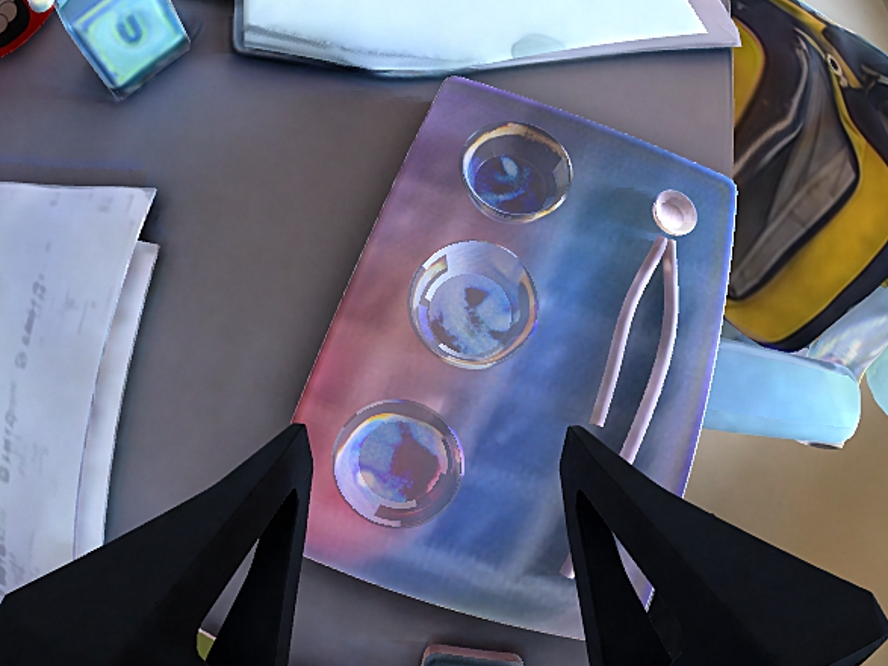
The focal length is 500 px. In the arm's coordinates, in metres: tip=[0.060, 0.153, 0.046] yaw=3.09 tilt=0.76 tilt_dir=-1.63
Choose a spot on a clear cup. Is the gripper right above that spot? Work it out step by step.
Clear cup: pixel (403, 444)
Going straight down, the gripper lands at: (434, 443)
Offset right in the picture ≈ -0.011 m
Offset up in the picture ≈ 0.000 m
Picture right, in the arm's axes = (cos(yaw), sin(yaw)) = (cos(3.09), sin(3.09)) = (-0.999, 0.052)
Picture up, in the arm's axes = (-sin(yaw), cos(yaw)) = (-0.052, -0.999)
Move = offset right · picture right + offset up · picture up = -0.011 · (-0.999, 0.052) + 0.000 · (-0.052, -0.999) = (0.011, -0.001) m
Goal = tip + move = (0.060, 0.153) + (0.011, -0.001) = (0.071, 0.152) m
Length of the move = √(0.011² + (-0.001)²) = 0.011 m
Lined up (within 0.02 m)? 0.011 < 0.02, so yes
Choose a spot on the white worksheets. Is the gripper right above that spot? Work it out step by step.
White worksheets: pixel (114, 370)
Going straight down, the gripper lands at: (434, 443)
Offset right in the picture ≈ -0.139 m
Offset up in the picture ≈ 0.020 m
Picture right, in the arm's axes = (cos(yaw), sin(yaw)) = (cos(3.09), sin(3.09)) = (-0.999, 0.052)
Picture up, in the arm's axes = (-sin(yaw), cos(yaw)) = (-0.052, -0.999)
Move = offset right · picture right + offset up · picture up = -0.139 · (-0.999, 0.052) + 0.020 · (-0.052, -0.999) = (0.138, -0.027) m
Goal = tip + move = (0.060, 0.153) + (0.138, -0.027) = (0.198, 0.126) m
Length of the move = √(0.138² + (-0.027)²) = 0.141 m
Lined up (within 0.02 m)? 0.141 ≥ 0.02, so no
